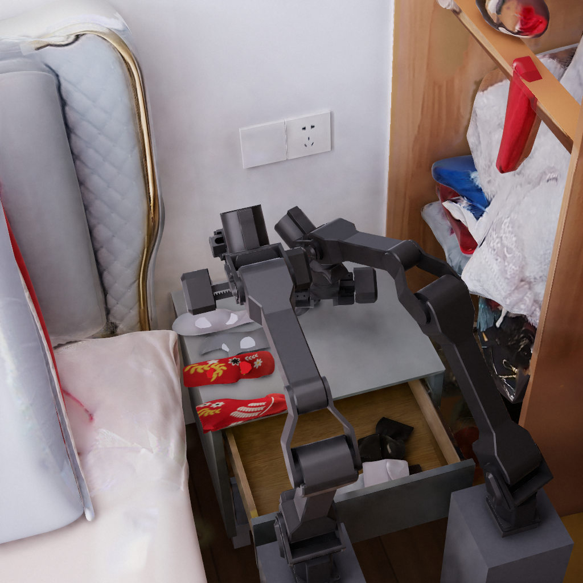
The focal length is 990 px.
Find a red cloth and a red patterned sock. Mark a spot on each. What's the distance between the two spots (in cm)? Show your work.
Red cloth: pixel (513, 136), depth ≈ 142.2 cm
Red patterned sock: pixel (204, 377), depth ≈ 175.3 cm
Difference across the image ≈ 60.2 cm
Depth difference = 175.3 - 142.2 = 33.1 cm
Distance = sqrt(difference across the image^2 + depth difference^2) = sqrt(60.2^2 + 33.1^2) = 68.7 cm
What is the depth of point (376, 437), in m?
1.764
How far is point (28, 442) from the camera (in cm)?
134.3
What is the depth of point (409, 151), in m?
1.822
